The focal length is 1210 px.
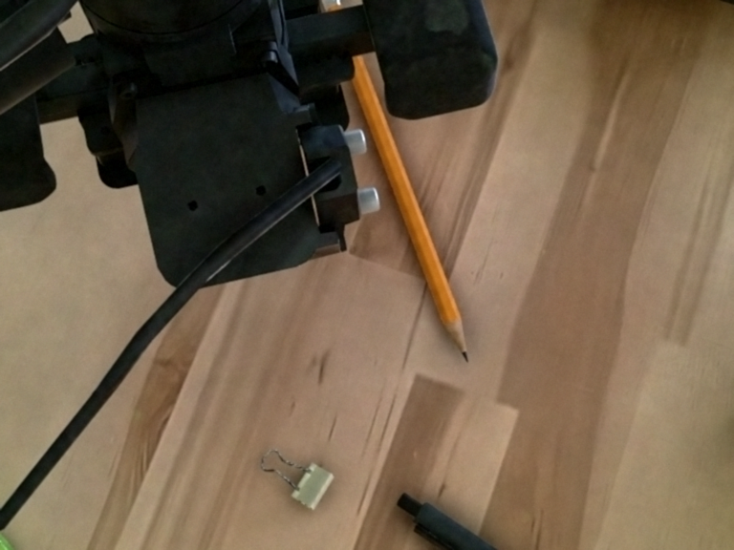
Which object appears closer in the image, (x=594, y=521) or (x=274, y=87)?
(x=274, y=87)

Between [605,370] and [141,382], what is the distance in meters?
0.189

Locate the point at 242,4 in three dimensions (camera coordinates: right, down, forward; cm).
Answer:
(-3.4, -7.3, 32.7)

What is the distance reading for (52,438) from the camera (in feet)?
1.599

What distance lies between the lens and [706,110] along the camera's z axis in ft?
1.722

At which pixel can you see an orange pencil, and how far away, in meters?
[412,220], 0.504 meters

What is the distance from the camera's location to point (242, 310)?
0.502 metres

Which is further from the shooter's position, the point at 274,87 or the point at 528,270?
the point at 528,270

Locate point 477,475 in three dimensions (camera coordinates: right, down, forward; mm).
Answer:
(44, 80, 478)

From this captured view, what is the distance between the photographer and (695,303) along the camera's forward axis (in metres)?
0.498

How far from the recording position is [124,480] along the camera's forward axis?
0.481 metres

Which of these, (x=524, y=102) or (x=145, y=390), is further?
(x=524, y=102)

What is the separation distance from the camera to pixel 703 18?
1.769 ft

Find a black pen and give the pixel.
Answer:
(435, 531)

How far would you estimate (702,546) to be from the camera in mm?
467

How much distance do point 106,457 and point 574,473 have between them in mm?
187

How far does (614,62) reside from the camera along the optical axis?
1.750ft

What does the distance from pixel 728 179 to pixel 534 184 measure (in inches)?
3.25
